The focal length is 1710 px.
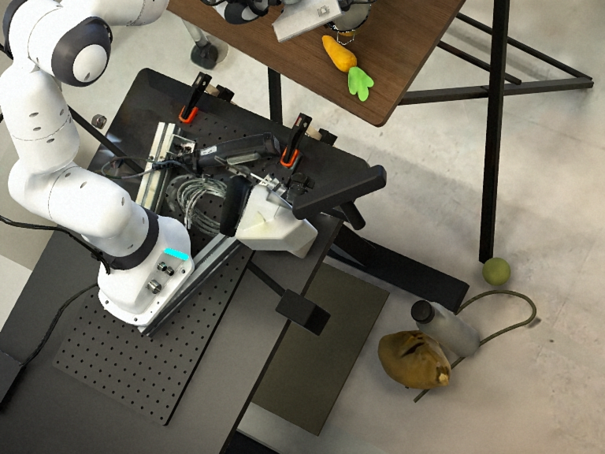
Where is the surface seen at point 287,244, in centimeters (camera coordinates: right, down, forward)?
(-2.7, 3.3, 320.9)

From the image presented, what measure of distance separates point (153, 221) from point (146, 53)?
1.360 m

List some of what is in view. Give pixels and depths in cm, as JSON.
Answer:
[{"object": "tennis ball", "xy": [498, 270], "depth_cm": 383.1}, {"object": "flask", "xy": [450, 329], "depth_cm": 369.9}, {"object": "carrot plushie", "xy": [345, 55], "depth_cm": 336.0}]

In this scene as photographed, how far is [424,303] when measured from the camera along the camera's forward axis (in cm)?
363.4

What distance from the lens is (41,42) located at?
2.826 m

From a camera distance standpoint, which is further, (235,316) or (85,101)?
(85,101)

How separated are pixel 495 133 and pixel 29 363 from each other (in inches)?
42.88

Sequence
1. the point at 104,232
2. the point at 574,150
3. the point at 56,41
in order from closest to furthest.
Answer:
the point at 56,41, the point at 104,232, the point at 574,150

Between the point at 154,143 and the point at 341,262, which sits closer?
the point at 154,143

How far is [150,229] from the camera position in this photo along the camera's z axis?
322.9 centimetres

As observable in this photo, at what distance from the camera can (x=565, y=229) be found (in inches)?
151.96

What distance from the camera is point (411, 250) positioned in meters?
4.009

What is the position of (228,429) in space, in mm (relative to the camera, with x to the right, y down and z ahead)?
(-142, 385, 3247)

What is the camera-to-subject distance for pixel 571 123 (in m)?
3.934

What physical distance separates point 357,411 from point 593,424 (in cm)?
56.2

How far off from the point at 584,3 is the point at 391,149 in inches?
22.55

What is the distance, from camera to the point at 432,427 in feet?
12.631

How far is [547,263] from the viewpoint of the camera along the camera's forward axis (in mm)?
3852
